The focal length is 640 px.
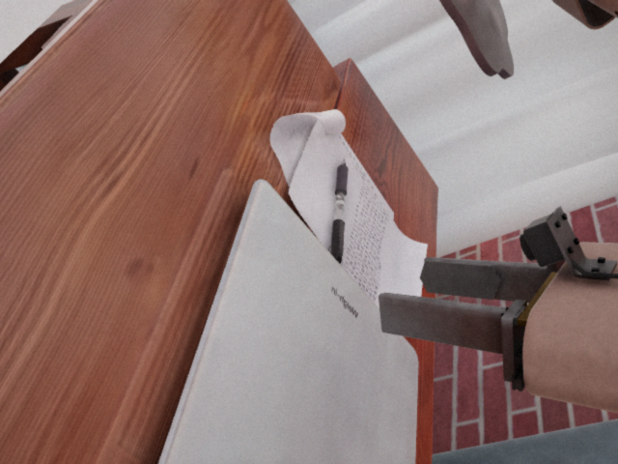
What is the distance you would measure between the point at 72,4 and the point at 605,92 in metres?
1.217

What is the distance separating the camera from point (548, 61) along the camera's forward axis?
132.1 cm

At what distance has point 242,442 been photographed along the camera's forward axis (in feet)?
1.275

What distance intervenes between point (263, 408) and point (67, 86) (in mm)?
237

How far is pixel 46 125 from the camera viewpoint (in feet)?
1.236

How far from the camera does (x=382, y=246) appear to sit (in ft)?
2.285

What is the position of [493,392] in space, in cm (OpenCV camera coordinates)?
(42.9, 37.3, 147.2)

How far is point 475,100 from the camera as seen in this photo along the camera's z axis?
1.425 meters

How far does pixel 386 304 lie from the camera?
0.397 meters

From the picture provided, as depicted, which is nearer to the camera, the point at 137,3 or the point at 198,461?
the point at 198,461

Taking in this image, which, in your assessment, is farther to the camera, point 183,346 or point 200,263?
point 200,263

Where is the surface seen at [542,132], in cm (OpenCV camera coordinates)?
(55.1, -23.4, 149.4)

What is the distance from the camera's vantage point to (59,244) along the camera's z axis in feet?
1.171

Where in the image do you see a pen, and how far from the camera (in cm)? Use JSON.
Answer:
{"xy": [340, 176], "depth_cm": 65.1}

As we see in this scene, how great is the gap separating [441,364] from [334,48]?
32.55 inches

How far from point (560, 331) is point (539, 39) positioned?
3.728 feet

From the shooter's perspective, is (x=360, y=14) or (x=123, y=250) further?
(x=360, y=14)

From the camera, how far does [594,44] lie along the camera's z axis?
50.53 inches
